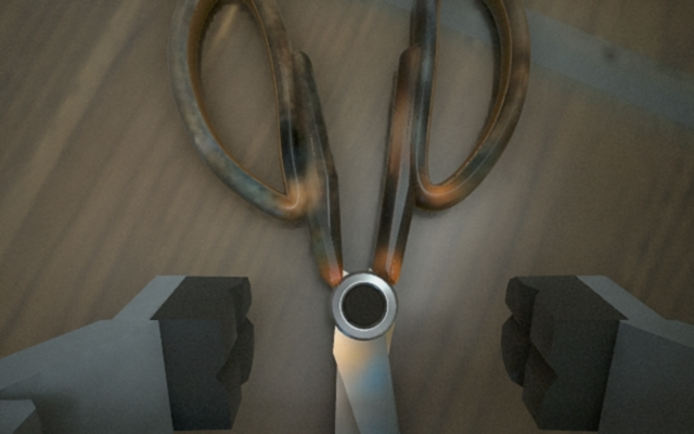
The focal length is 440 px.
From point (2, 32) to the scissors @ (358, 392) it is 17 centimetres.
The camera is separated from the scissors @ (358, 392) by 13 centimetres.
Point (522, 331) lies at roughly 7 centimetres from the camera.
